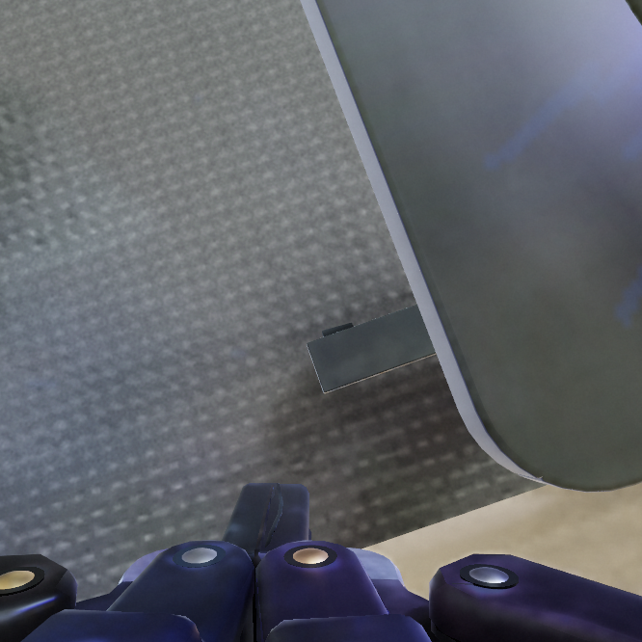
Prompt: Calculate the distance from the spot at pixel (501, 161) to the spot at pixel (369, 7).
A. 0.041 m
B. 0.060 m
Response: A. 0.041 m

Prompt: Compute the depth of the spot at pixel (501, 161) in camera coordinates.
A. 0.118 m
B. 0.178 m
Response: A. 0.118 m

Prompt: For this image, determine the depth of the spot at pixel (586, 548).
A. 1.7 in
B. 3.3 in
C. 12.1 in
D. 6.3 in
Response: D. 6.3 in

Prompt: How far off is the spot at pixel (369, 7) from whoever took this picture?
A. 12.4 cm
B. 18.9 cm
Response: A. 12.4 cm

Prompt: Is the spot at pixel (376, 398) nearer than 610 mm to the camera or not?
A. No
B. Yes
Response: A. No

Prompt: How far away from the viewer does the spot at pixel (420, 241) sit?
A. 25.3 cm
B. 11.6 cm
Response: B. 11.6 cm

